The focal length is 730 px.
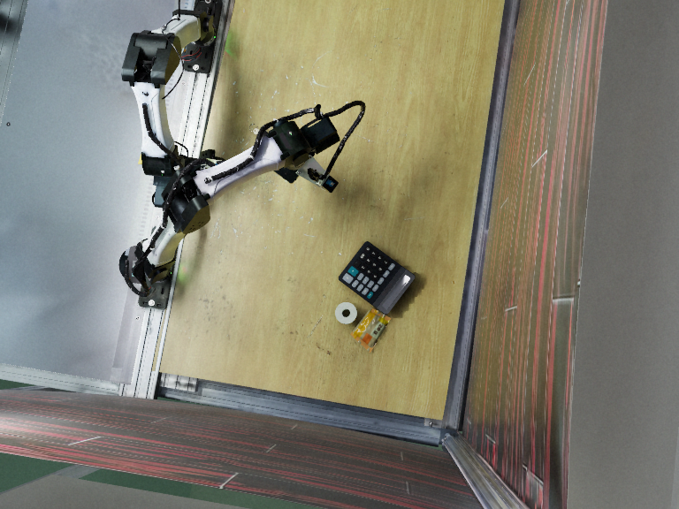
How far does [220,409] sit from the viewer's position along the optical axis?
65.19 inches

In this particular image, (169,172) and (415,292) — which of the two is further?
(415,292)

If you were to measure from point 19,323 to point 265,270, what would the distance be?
0.622m

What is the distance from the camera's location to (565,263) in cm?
88.1

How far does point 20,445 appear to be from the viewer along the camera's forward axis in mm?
888

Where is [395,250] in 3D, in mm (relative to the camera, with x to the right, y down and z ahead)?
(137, -10, 1774)

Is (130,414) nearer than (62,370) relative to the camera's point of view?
Yes

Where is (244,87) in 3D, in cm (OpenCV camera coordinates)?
(-24.2, -42.4, 184.8)

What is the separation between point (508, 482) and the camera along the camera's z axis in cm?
109.7

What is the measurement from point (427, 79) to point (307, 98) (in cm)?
30.6

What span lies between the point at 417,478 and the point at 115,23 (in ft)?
4.548

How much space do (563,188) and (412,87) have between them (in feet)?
3.149

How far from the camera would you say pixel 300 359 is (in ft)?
5.749

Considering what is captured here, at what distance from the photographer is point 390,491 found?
100.0cm

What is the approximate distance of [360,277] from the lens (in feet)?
5.761

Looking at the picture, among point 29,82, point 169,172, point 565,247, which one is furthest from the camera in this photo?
point 29,82

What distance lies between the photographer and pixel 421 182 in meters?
1.793
